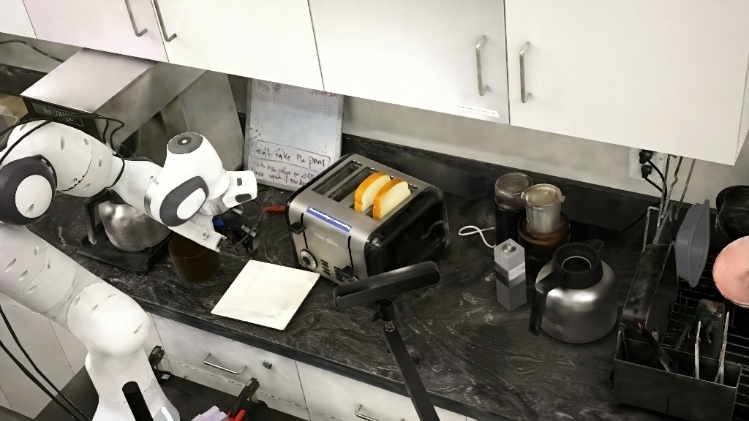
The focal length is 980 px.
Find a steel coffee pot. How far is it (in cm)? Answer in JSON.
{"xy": [562, 300], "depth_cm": 190.3}
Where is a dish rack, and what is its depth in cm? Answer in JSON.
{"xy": [663, 236], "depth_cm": 199.8}
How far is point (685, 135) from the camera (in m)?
1.62
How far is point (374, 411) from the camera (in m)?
2.06
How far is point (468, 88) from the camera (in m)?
1.78
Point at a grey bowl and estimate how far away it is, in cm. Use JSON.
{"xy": [687, 253], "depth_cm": 188.2}
